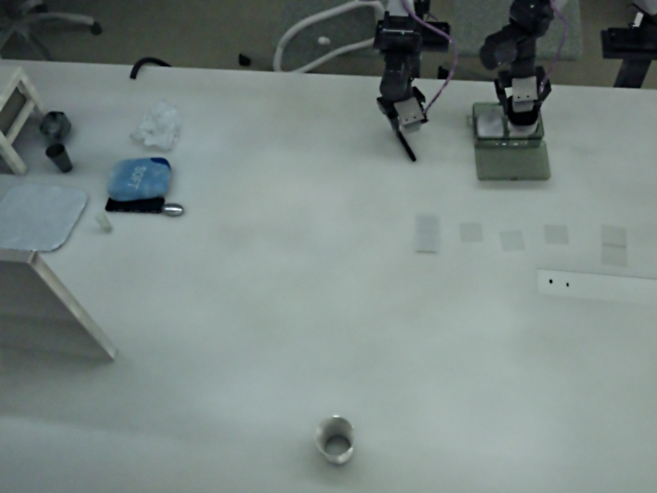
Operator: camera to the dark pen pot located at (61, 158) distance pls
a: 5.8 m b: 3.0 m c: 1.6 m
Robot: c
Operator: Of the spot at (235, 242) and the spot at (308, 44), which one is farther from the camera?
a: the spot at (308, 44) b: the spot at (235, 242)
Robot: a
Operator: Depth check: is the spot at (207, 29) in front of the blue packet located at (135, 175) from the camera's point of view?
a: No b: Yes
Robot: a
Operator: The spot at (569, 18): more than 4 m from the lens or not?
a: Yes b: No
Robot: b
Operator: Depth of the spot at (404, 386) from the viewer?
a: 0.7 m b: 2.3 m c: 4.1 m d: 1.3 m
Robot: d
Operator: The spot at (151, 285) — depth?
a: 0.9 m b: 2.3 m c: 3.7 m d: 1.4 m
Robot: d
